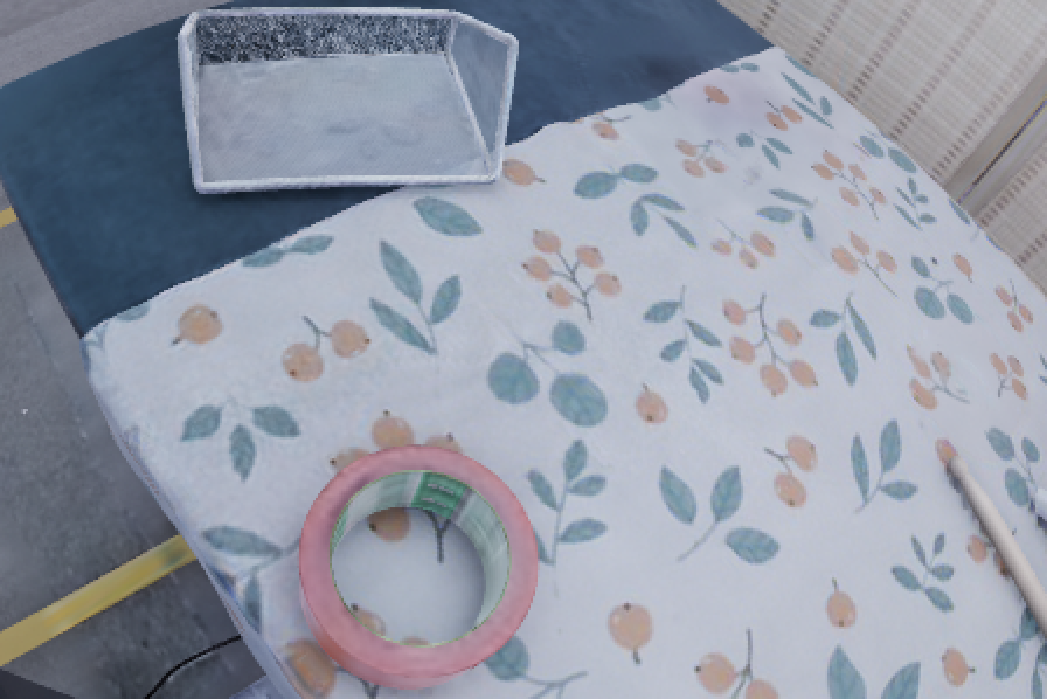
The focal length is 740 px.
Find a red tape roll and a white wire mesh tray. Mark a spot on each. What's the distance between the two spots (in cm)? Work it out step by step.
Red tape roll: at (494, 506), depth ≈ 31.8 cm
White wire mesh tray: at (260, 132), depth ≈ 47.5 cm
Offset in the image plane ≈ 26.1 cm
Depth offset = 47.5 − 31.8 = 15.7 cm
Distance = √(offset in the image plane² + depth offset²) = √(26.1² + 15.7²) = 30.5 cm
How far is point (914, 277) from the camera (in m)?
0.537
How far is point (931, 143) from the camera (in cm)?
69.9
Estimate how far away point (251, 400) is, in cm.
37.3
